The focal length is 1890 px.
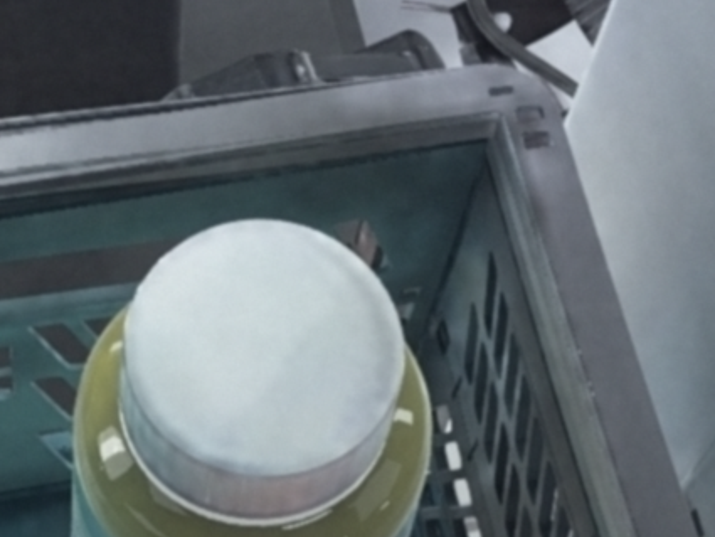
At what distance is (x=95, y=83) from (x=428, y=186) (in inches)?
44.55

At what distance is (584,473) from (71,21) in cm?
110.1

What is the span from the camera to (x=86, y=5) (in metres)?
1.347

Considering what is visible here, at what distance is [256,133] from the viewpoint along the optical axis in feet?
1.025

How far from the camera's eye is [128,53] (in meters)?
1.413

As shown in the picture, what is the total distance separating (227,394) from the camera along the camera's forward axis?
0.838 feet

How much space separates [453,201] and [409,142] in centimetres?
2.6

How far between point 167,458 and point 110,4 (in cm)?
112.6

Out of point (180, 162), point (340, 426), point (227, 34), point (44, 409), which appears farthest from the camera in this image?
point (227, 34)

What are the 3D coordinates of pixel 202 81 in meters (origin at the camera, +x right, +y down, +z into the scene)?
(-0.064, -0.078, 0.788)

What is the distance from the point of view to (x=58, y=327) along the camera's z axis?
1602 mm

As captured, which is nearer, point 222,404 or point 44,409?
point 222,404

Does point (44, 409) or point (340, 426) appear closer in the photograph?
point (340, 426)

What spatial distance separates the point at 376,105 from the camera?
317mm

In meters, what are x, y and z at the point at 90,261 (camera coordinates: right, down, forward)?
(-0.230, -0.006, 1.633)

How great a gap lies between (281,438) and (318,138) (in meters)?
0.075

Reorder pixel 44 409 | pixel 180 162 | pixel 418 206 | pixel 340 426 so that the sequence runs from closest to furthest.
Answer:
1. pixel 340 426
2. pixel 180 162
3. pixel 418 206
4. pixel 44 409

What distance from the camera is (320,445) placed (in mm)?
253

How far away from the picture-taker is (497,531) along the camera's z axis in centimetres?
37.1

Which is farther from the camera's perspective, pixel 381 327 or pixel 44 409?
pixel 44 409

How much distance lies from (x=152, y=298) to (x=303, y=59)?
1.757 ft

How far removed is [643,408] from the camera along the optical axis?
0.296 m

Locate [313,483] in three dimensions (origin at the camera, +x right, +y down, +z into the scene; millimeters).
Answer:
(-6, 29, 256)
